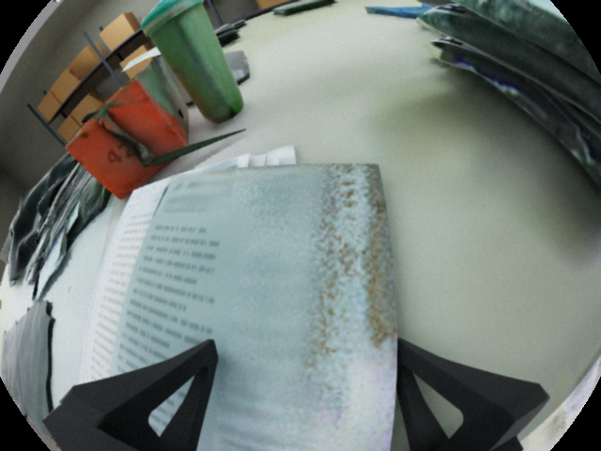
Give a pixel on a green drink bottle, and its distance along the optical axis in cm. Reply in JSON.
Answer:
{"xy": [176, 39], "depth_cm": 16.8}

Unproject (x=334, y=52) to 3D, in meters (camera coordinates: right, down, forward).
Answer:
(0.060, -0.305, 0.326)

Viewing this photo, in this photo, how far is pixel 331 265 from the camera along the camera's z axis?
120 millimetres

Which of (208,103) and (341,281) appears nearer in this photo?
(341,281)

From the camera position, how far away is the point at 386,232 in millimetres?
122

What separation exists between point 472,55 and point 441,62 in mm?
72

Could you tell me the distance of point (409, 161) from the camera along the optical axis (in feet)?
0.529

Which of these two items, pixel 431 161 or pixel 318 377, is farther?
pixel 431 161

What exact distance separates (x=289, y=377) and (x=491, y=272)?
0.419 ft

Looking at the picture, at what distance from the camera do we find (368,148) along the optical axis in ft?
0.589

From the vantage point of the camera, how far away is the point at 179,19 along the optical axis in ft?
0.498

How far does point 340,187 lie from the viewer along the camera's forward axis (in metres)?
0.145

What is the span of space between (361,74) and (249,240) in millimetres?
262

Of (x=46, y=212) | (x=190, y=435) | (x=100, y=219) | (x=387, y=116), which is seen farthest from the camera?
(x=46, y=212)

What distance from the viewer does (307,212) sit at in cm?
14.1

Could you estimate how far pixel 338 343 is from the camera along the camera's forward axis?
99 mm

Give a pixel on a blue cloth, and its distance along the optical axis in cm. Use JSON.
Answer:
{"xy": [405, 13], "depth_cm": 39.3}

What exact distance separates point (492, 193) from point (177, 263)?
0.764ft

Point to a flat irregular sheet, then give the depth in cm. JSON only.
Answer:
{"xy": [51, 305], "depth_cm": 21.8}

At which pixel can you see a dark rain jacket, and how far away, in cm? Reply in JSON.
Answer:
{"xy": [59, 171], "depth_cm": 54.9}

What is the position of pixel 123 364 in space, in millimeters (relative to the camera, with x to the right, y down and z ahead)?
(-129, 101, 113)
